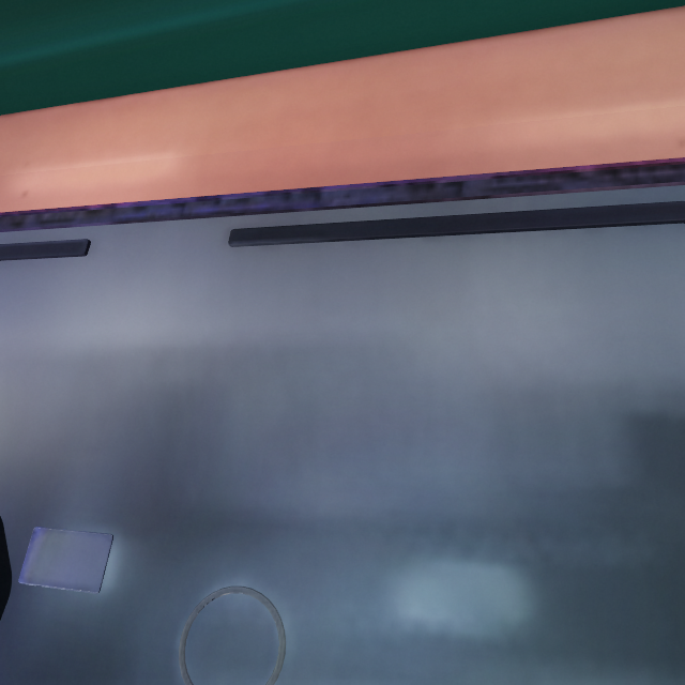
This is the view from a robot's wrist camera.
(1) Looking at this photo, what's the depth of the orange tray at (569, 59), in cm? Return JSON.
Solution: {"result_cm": 19}
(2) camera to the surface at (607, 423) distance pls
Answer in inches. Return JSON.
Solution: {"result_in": 6}
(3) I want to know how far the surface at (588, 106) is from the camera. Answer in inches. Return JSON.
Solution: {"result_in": 7}
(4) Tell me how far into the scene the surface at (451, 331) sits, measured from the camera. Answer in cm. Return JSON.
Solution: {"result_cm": 16}
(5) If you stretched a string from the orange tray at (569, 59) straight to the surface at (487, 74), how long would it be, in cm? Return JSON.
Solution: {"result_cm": 2}
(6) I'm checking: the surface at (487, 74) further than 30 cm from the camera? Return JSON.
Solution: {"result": false}
